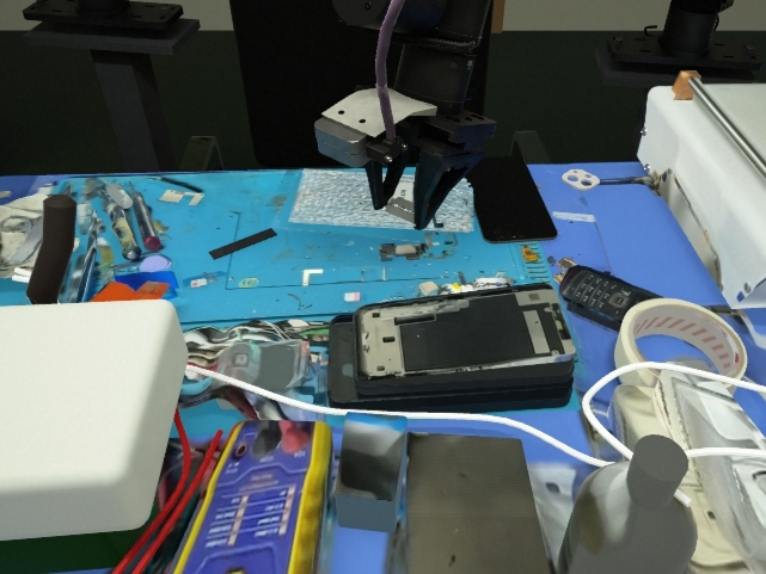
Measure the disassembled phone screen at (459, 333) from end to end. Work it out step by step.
Real size ≈ 14.9 cm
Endpoints: (355, 338), (568, 328)
Size in the image = √((568 − 355)² + (338 − 328)²) = 213 px
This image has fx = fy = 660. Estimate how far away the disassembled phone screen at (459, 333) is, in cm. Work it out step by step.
Distance from the camera = focal length × real size / size in the image = 660 × 14.9 / 213 = 46.2 cm
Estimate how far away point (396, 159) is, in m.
0.574
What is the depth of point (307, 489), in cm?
38.1
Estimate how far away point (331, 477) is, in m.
0.416
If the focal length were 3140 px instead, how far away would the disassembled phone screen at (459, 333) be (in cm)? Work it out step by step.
Distance from the camera = focal length × real size / size in the image = 3140 × 14.9 / 213 = 219.7 cm
